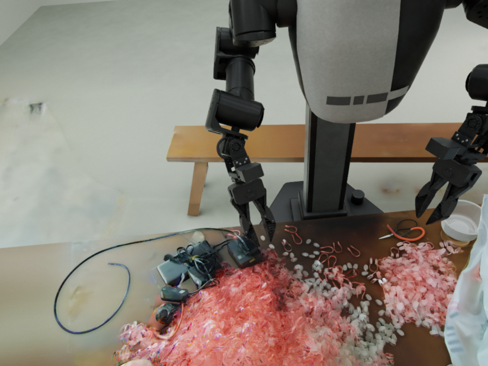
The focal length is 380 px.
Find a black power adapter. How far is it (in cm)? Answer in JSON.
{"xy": [172, 295], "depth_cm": 95.3}
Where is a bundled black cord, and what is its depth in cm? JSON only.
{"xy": [191, 258], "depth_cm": 101.1}
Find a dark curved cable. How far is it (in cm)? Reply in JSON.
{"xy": [79, 332], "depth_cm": 94.8}
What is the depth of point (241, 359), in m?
0.81
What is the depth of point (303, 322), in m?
0.88
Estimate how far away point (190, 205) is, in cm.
201.7
